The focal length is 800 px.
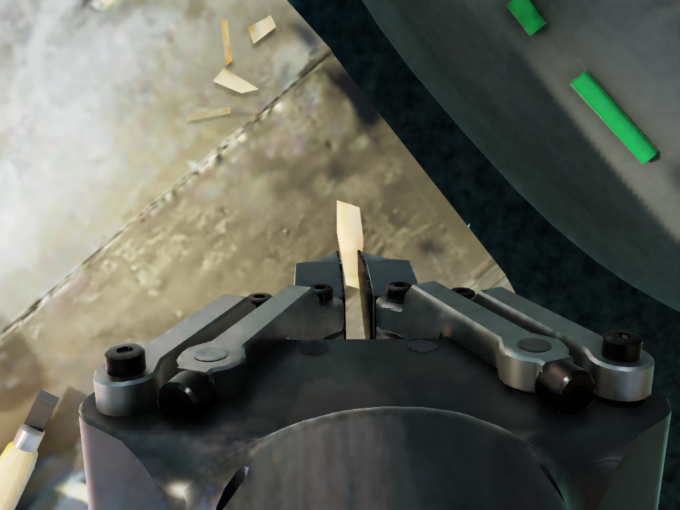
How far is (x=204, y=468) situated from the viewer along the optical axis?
0.109m

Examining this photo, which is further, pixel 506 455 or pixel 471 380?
pixel 471 380

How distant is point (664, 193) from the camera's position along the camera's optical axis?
314mm

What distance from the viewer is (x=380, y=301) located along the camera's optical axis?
16.9 centimetres

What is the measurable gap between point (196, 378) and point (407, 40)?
0.998 feet

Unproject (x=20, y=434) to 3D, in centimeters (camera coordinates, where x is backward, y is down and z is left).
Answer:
(-27.2, 6.1, 10.9)

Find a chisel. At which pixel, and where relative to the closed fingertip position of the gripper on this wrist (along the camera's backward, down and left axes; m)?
[11,473], offset (-0.033, 0.074, 0.114)

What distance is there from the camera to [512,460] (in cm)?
9.3

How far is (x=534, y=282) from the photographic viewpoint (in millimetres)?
548

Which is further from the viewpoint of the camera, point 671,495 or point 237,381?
point 671,495

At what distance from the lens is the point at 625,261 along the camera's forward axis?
0.385m

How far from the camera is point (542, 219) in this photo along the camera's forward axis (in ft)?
1.782

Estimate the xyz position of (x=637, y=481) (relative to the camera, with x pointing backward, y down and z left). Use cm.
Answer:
(-12.0, 3.4, -4.5)

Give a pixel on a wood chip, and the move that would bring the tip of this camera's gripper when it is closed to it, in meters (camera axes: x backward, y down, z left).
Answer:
[351,226], offset (0.007, -0.009, -0.001)

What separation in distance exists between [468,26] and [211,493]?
0.260m

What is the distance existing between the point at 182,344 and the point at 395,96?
1.381ft

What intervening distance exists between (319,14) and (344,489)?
1.564ft

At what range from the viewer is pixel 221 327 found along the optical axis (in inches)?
5.65

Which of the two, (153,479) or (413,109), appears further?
(413,109)
